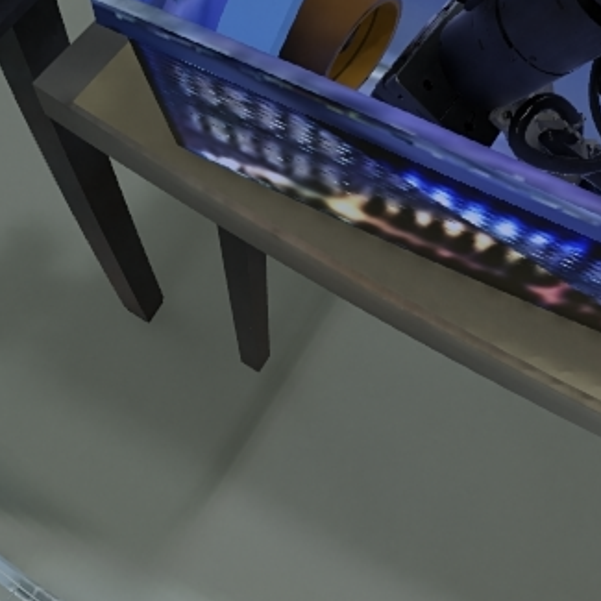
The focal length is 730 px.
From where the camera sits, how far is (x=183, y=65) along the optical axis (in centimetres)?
36.2

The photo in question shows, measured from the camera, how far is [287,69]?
0.319m

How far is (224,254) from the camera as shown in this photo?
2.603 ft

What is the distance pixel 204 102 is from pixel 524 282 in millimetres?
211

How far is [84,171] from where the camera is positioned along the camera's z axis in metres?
0.770

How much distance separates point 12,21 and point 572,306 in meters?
0.441

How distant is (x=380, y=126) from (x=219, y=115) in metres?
0.118

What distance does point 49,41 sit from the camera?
58.3 cm

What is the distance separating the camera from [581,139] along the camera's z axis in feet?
1.209

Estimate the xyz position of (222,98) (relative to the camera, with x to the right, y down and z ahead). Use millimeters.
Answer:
(-42, -106, 376)

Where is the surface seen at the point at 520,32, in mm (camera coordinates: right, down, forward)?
(99, -119, 301)

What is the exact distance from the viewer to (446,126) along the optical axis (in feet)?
1.178

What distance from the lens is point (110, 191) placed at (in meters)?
0.854

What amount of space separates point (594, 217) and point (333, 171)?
0.149m
